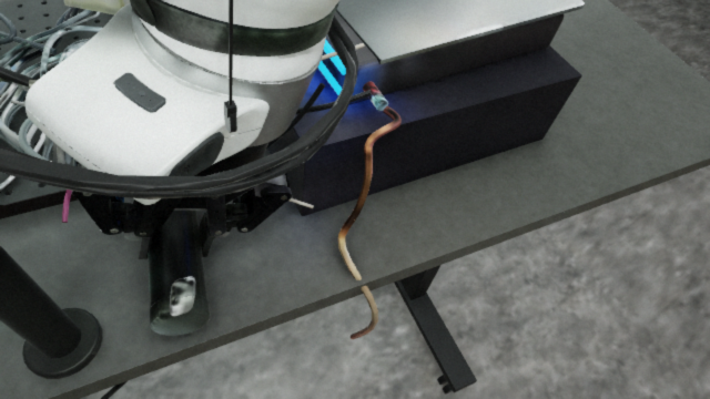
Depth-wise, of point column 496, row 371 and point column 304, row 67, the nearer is point column 304, row 67.
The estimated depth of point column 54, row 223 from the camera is 414mm.
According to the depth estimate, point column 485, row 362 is 1406mm from the camera.
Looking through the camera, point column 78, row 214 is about 422mm away.
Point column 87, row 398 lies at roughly 1207mm from the camera.
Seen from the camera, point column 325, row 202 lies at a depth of 448mm.
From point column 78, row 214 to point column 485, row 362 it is 1254mm.
